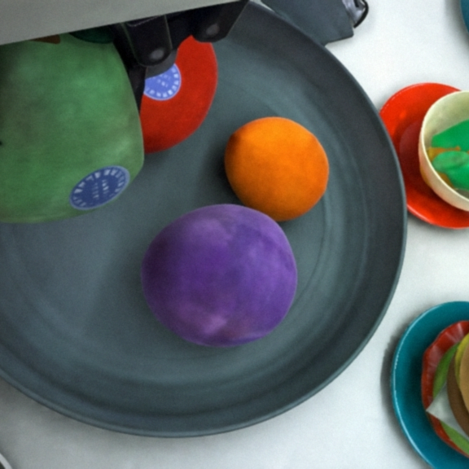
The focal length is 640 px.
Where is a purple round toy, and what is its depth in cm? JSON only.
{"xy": [202, 262], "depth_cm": 26.8}
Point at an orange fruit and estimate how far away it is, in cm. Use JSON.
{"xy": [279, 174], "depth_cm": 32.6}
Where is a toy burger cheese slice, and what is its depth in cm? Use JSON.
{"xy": [457, 361], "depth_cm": 32.7}
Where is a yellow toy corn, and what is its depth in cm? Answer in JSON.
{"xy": [458, 153], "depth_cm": 37.5}
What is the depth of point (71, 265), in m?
0.328
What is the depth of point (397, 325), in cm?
37.5
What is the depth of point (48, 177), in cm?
19.7
